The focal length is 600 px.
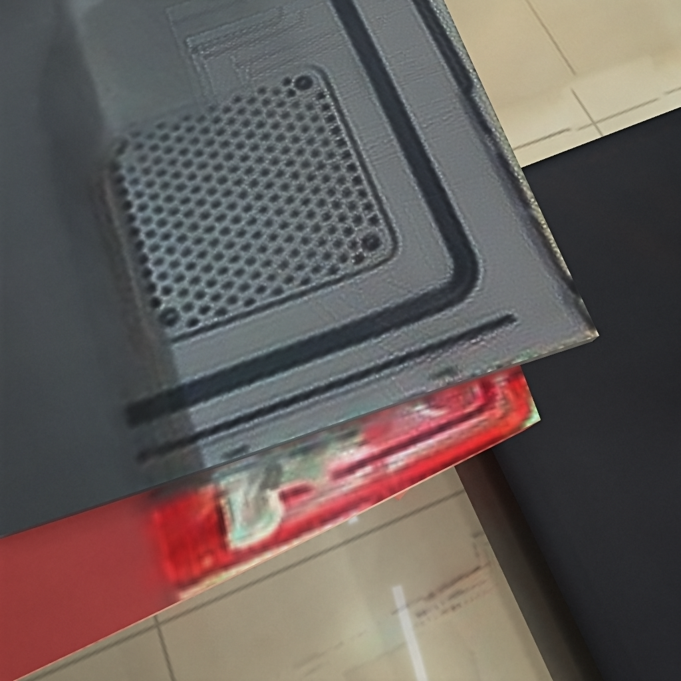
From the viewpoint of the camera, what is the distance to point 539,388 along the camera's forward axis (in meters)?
0.499

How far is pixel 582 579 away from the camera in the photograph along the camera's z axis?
0.456 m

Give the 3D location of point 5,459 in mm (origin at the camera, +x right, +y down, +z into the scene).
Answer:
(-155, 55, 276)

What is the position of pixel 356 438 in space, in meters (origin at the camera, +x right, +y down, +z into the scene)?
(0.008, 0.047, 0.284)

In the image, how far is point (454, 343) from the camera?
0.284 m

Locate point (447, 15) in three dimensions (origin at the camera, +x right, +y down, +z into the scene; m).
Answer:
(0.061, -0.186, 0.342)

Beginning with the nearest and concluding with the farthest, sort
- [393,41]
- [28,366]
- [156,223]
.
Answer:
[28,366] < [156,223] < [393,41]

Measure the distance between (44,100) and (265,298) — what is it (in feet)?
0.591

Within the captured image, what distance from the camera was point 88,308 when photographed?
0.299 metres

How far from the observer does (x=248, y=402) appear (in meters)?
0.281

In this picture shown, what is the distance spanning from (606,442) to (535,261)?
0.838 feet

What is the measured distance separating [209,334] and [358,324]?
0.240 feet

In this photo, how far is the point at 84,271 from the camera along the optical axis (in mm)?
305

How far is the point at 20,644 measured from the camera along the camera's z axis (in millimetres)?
261

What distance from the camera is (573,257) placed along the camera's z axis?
1.756ft

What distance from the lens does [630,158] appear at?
0.564m

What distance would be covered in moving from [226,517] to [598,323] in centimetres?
37.8

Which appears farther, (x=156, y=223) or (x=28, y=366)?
(x=156, y=223)

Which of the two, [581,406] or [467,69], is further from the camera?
[581,406]

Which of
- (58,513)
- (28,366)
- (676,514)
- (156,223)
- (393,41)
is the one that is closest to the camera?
(58,513)

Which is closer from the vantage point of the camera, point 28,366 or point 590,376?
point 28,366

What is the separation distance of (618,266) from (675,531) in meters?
0.224

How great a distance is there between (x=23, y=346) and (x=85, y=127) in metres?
0.128
